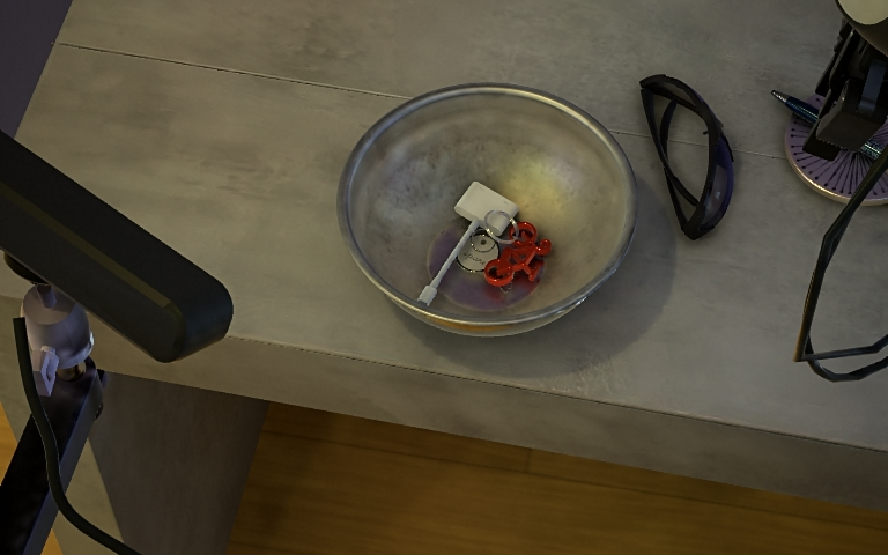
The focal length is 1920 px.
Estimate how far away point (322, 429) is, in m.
2.12
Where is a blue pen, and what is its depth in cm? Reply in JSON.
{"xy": [785, 98], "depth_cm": 138.1}
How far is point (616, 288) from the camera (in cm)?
131.1
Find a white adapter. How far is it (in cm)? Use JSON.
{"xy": [473, 208], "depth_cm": 132.7}
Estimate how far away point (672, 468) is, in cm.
132.2
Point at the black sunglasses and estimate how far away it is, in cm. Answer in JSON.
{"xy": [674, 88], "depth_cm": 138.9}
